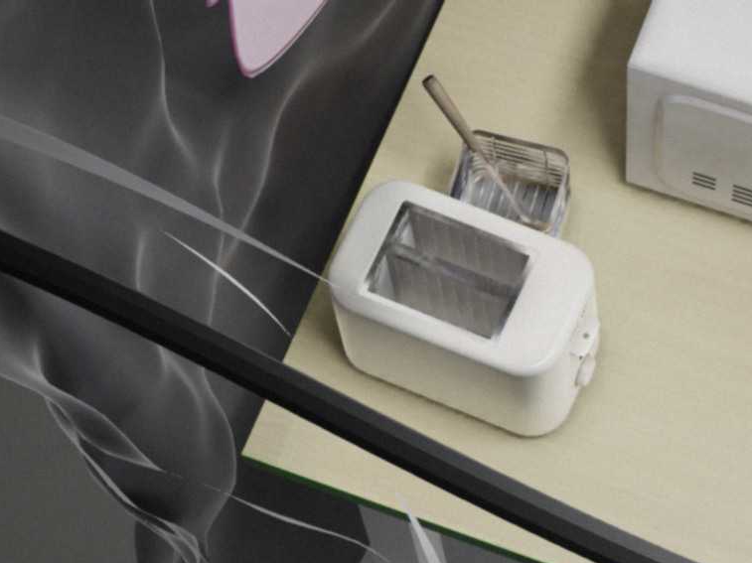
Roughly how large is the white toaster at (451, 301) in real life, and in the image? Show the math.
Physical size ≈ 25.1 cm
Endpoints: (334, 255), (593, 358)
Apparent size = √((593 - 334)² + (358 - 255)²) = 279 px
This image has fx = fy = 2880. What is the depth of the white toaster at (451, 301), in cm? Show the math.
Depth = focal length · physical size / apparent size = 2880 · 25.1 / 279 = 259.1 cm
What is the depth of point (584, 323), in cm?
245.7
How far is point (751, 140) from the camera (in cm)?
244.1
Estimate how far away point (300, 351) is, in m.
2.603
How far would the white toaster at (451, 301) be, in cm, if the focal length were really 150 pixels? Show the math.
Depth = focal length · physical size / apparent size = 150 · 25.1 / 279 = 13.5 cm
